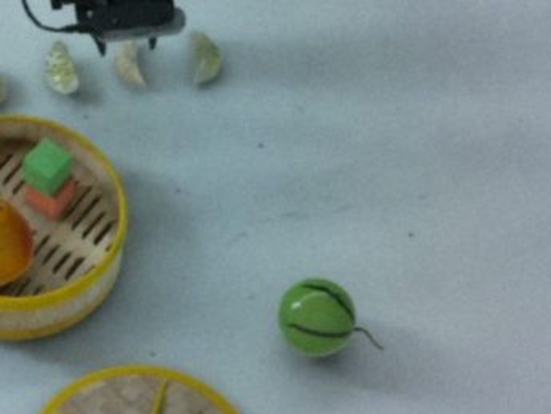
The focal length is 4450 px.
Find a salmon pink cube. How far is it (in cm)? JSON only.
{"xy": [53, 210], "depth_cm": 430.8}
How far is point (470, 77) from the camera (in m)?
4.484
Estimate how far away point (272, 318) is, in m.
4.308
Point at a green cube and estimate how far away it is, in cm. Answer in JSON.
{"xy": [43, 162], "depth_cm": 427.8}
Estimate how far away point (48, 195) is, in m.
4.292
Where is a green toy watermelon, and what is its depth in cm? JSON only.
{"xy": [317, 330], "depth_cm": 423.0}
